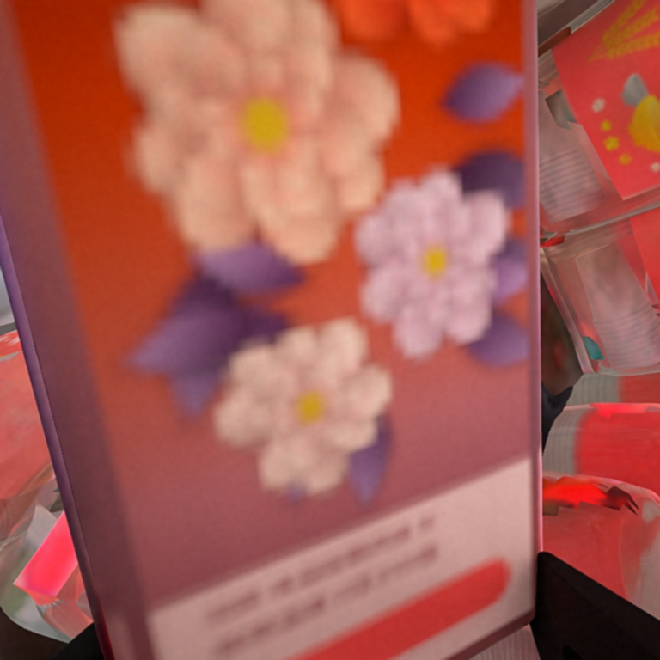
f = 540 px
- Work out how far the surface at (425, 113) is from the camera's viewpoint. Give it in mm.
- around 68 millimetres
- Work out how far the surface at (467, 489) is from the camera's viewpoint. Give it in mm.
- around 83 millimetres
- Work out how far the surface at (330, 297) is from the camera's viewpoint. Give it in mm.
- around 67 millimetres
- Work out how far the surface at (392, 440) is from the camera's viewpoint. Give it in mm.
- around 75 millimetres
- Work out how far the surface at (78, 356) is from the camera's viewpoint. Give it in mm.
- around 55 millimetres
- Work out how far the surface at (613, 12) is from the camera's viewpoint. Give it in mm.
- around 391 millimetres
